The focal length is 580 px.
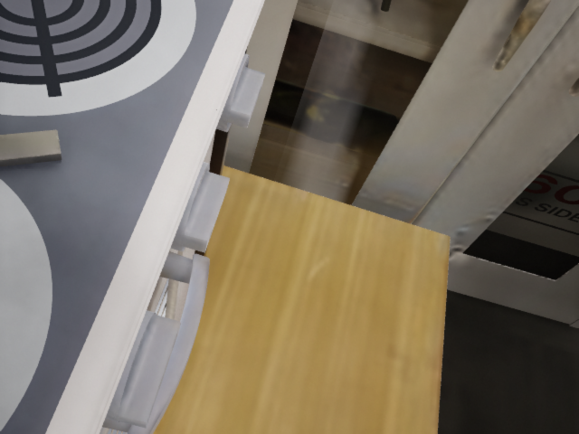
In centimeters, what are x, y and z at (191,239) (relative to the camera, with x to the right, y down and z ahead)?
(-3.9, 0.9, 23.3)

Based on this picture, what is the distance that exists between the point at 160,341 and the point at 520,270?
1.02 metres

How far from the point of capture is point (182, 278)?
30.4cm

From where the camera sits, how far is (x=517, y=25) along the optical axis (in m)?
0.66

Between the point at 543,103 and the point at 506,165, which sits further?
the point at 506,165

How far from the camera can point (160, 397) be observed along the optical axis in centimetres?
26.3

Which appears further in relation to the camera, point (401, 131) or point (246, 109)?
point (401, 131)

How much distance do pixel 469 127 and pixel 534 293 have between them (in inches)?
19.18

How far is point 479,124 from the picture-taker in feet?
2.73

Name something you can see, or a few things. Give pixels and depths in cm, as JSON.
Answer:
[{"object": "rectangular bar", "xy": [42, 147], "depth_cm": 17.6}]

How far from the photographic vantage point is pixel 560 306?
1.19 m

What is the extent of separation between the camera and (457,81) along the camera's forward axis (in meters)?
0.78

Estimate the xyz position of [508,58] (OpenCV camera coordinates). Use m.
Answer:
(0.264, -0.191, 0.699)

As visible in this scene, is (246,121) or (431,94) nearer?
(246,121)

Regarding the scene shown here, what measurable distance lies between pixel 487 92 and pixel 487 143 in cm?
9.8

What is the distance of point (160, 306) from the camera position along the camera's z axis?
1.457 feet

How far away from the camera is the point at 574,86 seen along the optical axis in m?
0.72

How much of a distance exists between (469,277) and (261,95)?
58.3 centimetres
